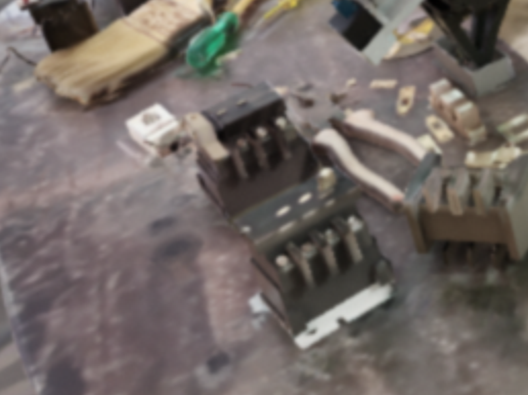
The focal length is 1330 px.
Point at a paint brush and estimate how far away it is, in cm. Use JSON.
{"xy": [121, 50], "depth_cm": 130.1}
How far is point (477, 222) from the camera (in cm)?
93.3
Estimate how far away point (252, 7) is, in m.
1.364
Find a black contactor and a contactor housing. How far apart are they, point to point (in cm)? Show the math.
Black contactor: pixel (324, 275), depth ≈ 92.3 cm
Contactor housing: pixel (438, 213), depth ≈ 94.1 cm
Gap across the image ≈ 9.0 cm
Depth gap = 94.1 - 92.3 = 1.8 cm
Total distance = sqrt(gap across the image^2 + depth gap^2) = sqrt(9.0^2 + 1.8^2) = 9.2 cm
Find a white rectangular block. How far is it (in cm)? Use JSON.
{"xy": [164, 142], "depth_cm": 116.9}
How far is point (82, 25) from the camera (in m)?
1.337
